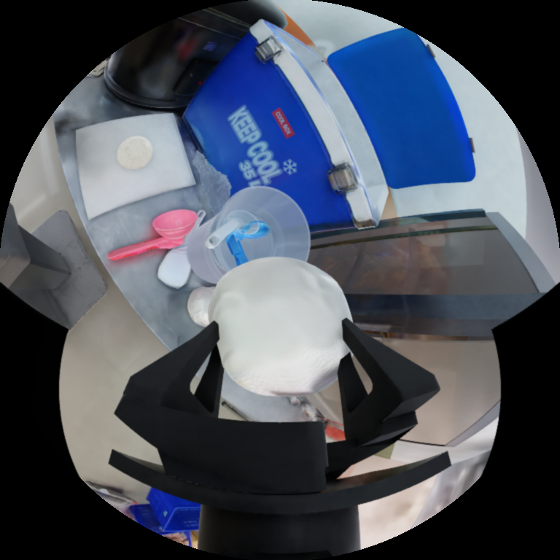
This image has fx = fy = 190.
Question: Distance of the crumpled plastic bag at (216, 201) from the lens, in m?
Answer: 0.439 meters.

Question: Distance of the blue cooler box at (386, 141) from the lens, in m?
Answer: 0.405 meters.

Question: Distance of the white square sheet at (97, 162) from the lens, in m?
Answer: 0.228 meters.

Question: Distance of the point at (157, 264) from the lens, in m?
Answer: 0.360 meters.

